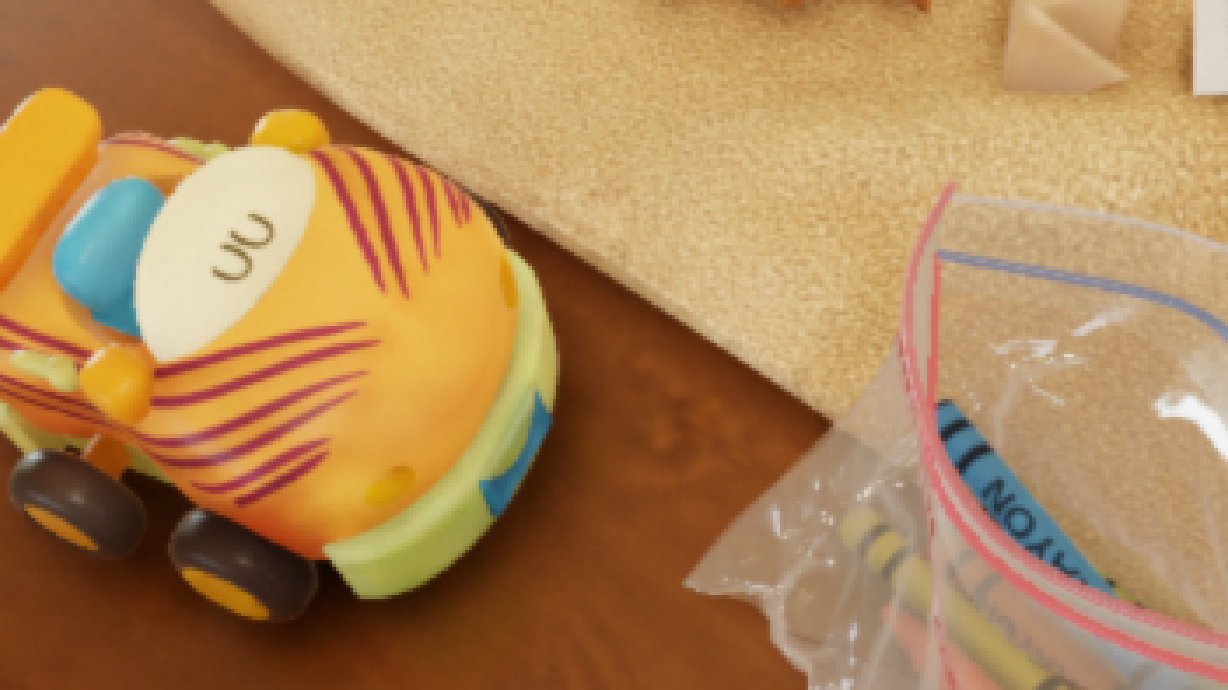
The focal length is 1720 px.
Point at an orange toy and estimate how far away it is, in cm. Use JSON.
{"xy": [274, 288], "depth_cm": 31.3}
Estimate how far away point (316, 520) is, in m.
0.312
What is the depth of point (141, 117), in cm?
44.2
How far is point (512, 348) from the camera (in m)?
0.334
